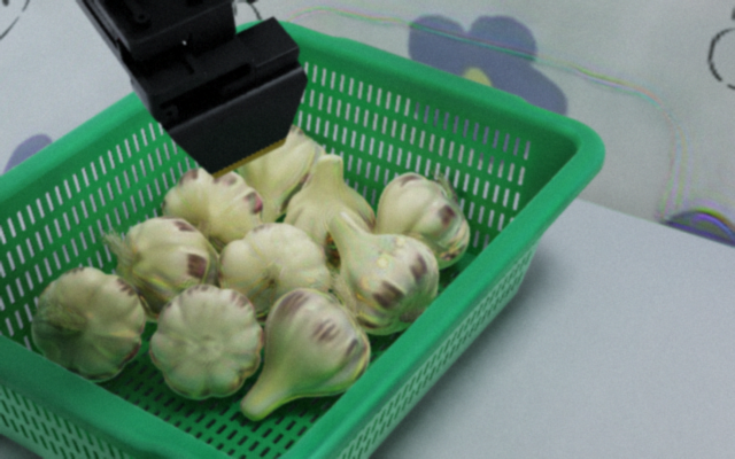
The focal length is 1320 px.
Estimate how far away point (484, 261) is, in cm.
68.0
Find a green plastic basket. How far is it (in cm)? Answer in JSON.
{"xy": [52, 391], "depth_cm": 60.0}
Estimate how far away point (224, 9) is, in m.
0.492
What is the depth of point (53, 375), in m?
0.607
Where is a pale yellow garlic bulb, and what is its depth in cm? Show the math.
Position in the image: (210, 319)
Edge pixels: (194, 399), (218, 288)
Apparent span = √((218 - 194)² + (399 - 288)²) = 114 px
Actual span ≈ 6.2 cm
Depth = focal length × actual span / apparent span = 1320 × 6.2 / 114 = 71.8 cm
